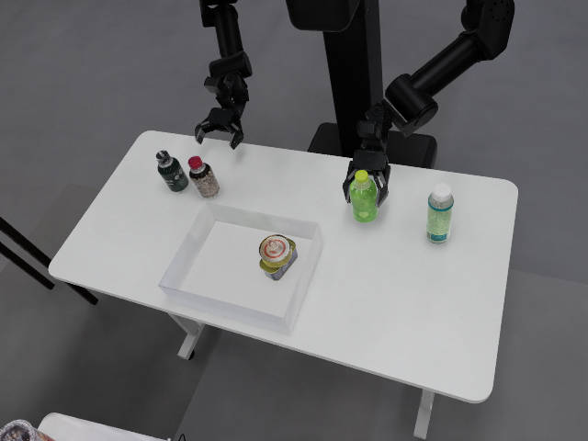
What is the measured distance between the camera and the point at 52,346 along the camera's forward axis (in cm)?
211.0

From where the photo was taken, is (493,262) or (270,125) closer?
(493,262)

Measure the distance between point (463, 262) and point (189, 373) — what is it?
1265 mm

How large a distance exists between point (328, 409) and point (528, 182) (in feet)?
4.402

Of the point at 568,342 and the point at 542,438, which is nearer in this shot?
the point at 542,438

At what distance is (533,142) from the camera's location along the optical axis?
2.259m

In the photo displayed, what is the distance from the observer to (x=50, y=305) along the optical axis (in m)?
2.246

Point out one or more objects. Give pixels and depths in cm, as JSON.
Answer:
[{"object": "rectangular can", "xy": [277, 274], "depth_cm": 114.6}, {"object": "round can", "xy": [273, 250], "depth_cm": 113.3}, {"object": "patterned bottle", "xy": [205, 176], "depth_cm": 131.0}, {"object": "dark bottle", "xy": [176, 174], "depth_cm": 136.5}, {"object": "green bottle", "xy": [361, 207], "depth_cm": 112.2}, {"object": "white bin", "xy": [242, 292], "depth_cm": 117.6}]

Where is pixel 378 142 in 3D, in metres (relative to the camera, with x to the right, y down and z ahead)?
(0.199, -0.184, 1.115)

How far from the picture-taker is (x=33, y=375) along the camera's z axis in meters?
2.045

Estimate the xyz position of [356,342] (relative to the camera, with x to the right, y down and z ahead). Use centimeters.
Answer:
(14.1, 27.2, 105.1)

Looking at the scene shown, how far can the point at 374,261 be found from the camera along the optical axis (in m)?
1.159

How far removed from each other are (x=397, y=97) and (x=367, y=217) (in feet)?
0.977

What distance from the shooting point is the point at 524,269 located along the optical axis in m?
1.899

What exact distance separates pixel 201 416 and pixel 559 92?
2.304 meters

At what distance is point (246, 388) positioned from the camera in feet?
6.019

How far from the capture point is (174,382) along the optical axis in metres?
1.904

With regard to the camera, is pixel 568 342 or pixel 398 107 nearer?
pixel 398 107
